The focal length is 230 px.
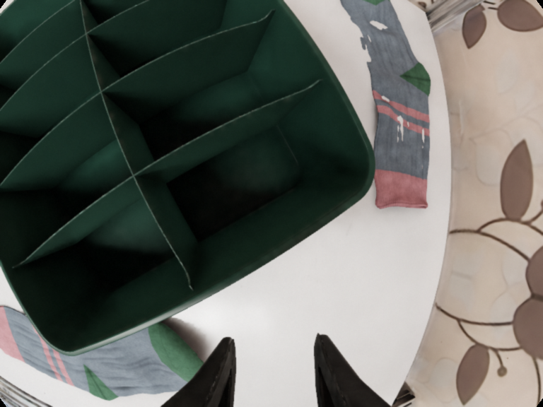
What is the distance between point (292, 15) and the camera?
10.2cm

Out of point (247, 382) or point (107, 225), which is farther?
point (247, 382)

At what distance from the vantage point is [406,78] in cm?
21.7

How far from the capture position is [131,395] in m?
0.16

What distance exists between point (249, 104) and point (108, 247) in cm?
17.2

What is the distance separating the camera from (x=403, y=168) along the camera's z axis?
0.712ft

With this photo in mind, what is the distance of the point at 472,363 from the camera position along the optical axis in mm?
190

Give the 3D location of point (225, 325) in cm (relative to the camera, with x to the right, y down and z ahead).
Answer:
(-4.1, 10.9, 18.4)

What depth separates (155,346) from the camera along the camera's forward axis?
0.517 feet

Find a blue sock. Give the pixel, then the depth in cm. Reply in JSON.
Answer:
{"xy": [404, 74], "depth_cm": 21.8}

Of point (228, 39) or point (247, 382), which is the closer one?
point (228, 39)

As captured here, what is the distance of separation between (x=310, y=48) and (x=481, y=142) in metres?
0.33

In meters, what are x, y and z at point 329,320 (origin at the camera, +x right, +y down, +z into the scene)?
(0.058, 0.117, 0.205)

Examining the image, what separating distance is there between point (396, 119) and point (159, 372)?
0.37 meters

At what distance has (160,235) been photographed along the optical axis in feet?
0.56

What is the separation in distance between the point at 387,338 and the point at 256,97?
0.30 metres

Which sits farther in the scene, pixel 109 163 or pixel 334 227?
pixel 334 227

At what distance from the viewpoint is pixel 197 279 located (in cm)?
11.2
